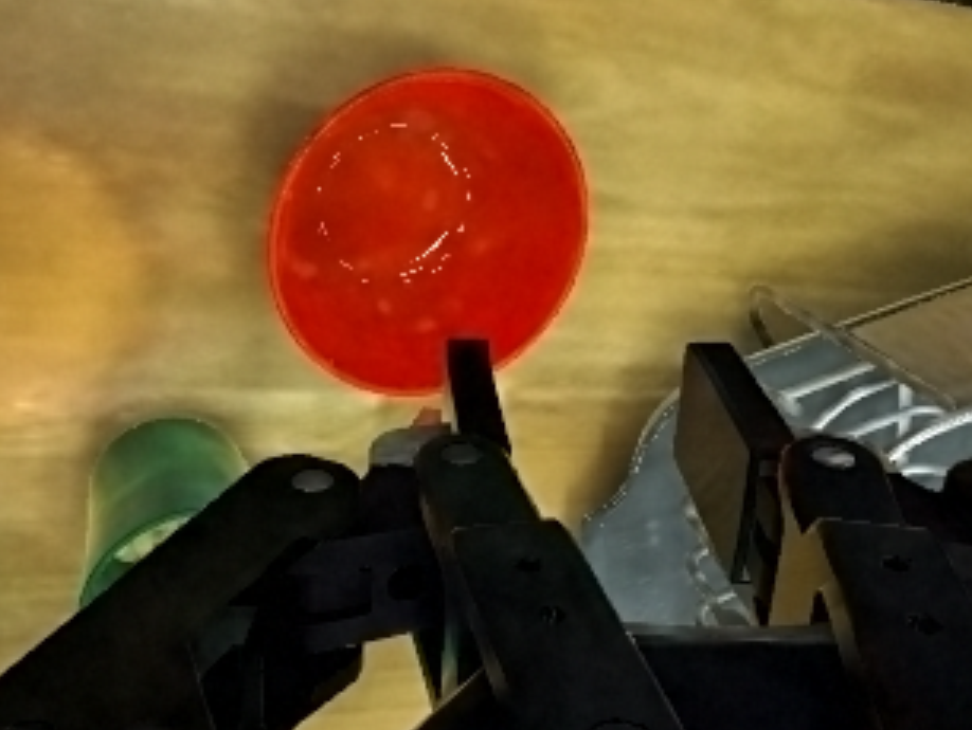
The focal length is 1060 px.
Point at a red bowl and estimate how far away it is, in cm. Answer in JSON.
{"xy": [503, 220], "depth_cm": 38.3}
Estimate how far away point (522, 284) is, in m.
0.376
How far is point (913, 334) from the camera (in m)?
0.393
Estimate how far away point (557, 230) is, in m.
0.364
